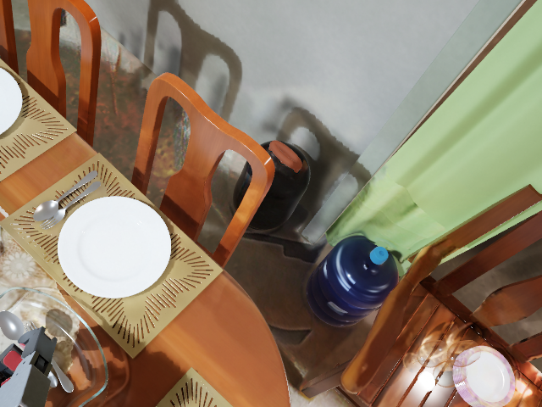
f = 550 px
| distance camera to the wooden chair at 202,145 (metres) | 1.30 |
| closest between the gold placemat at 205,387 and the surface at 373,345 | gold placemat at 205,387 |
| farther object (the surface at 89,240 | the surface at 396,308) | surface at 396,308 |
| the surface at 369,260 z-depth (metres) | 1.93 |
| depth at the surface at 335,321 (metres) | 2.18 |
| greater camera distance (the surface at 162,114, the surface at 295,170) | surface at 295,170 |
